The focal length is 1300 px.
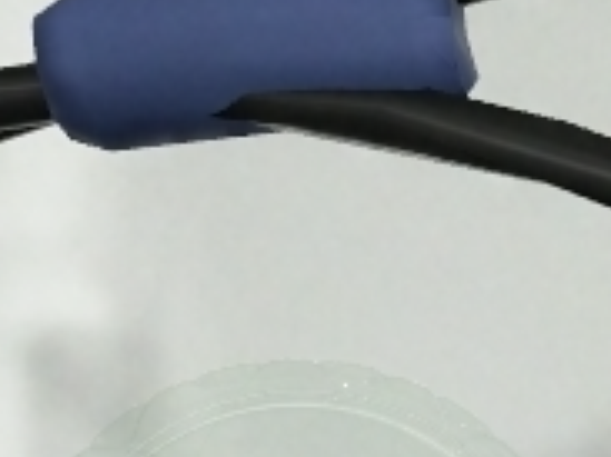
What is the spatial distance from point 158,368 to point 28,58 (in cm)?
7.1

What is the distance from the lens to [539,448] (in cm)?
27.0

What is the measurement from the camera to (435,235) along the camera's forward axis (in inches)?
10.84

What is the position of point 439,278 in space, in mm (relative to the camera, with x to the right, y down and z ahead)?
(28, 11, 275)

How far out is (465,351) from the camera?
0.896 feet

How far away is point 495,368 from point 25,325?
0.100 meters

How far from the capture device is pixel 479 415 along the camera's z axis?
27.2 cm

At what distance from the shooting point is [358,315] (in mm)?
276

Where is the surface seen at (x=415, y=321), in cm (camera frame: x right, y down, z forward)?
(2.3, 2.0, 27.5)

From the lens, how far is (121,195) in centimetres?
28.2

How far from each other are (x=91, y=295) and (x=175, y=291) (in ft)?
0.058

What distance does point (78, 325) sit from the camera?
0.282 metres

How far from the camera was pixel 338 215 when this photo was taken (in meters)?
0.277

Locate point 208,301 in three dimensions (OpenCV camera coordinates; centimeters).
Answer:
(-2.0, 1.6, 27.9)

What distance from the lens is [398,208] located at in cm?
27.6
